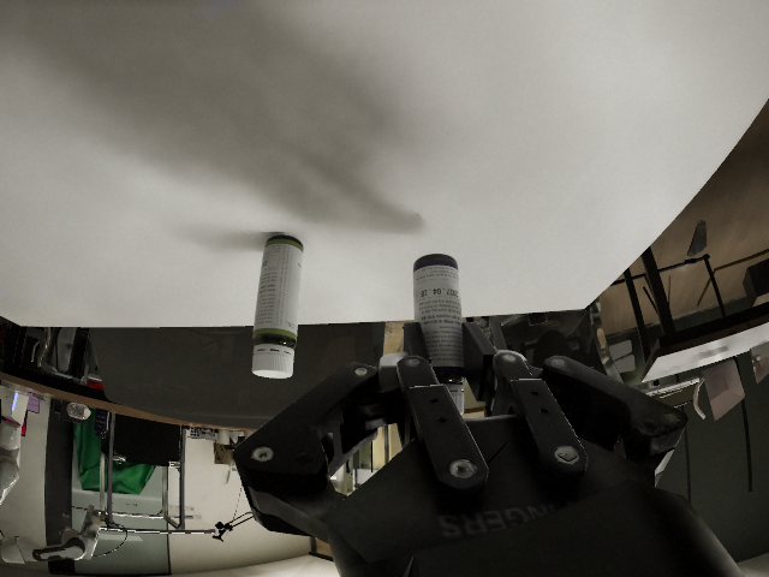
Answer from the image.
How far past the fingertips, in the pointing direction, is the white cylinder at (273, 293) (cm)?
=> 2.0 centimeters from the fingertips.
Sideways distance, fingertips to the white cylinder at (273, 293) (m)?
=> 0.084 meters left.
